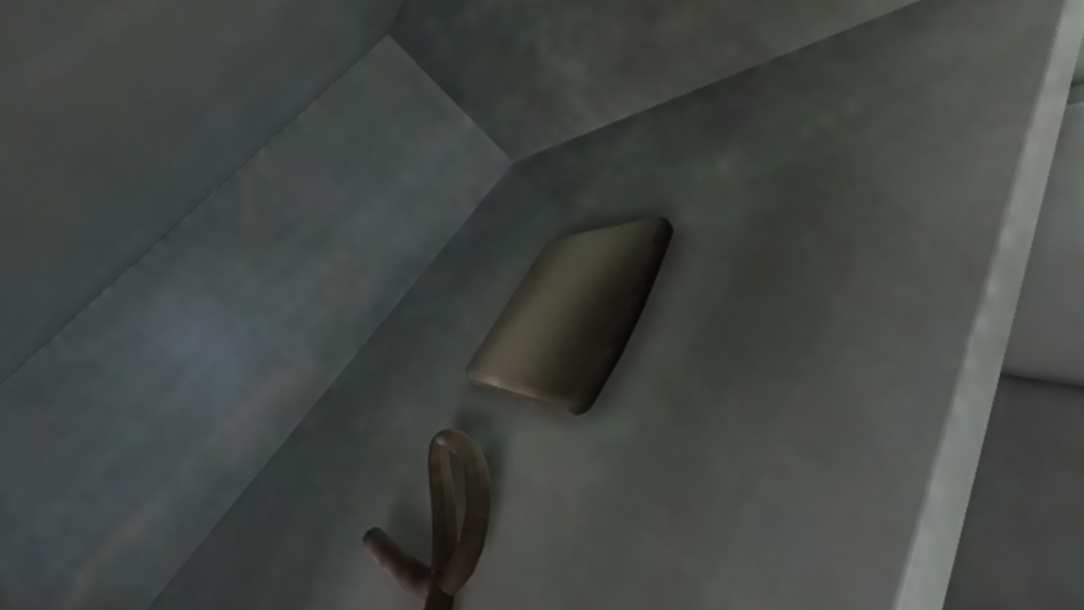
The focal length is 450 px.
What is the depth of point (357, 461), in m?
0.268
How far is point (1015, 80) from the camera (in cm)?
13.3
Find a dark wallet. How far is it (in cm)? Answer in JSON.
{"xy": [562, 320], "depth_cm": 19.7}
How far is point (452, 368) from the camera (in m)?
0.264
